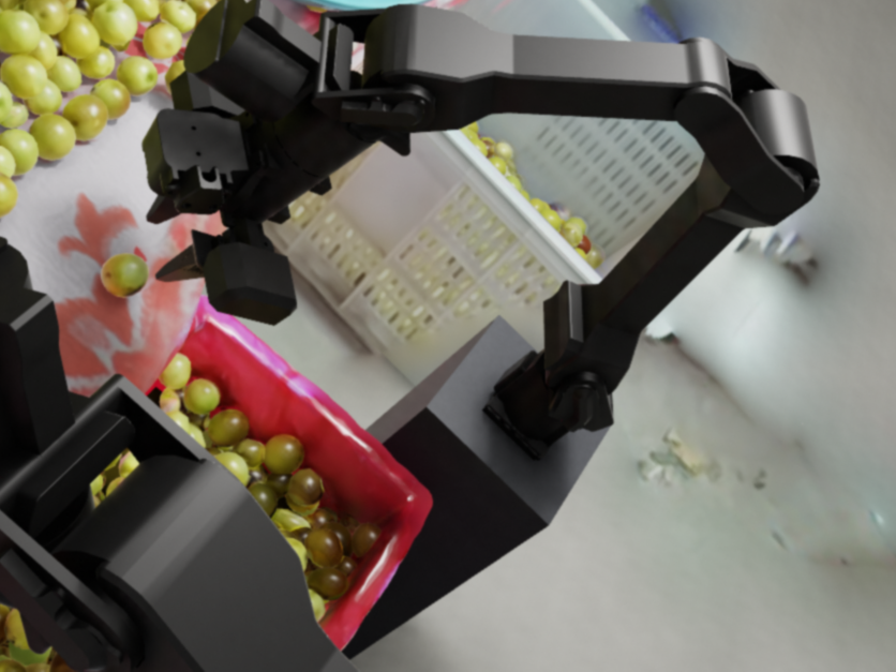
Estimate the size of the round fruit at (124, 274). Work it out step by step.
Physical span ≈ 3.3 cm
Edges: (108, 291), (141, 258)
Apparent span = √((141 − 108)² + (291 − 258)²) = 47 px
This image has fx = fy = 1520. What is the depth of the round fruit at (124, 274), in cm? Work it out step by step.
Distance from the camera = focal length × physical span ÷ apparent span = 1520 × 3.3 ÷ 47 = 106.7 cm
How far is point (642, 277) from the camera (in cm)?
110.4
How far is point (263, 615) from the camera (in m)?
0.513
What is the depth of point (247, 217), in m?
1.017
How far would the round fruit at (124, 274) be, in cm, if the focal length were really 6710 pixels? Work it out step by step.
Distance from the camera = focal length × physical span ÷ apparent span = 6710 × 3.3 ÷ 47 = 471.1 cm
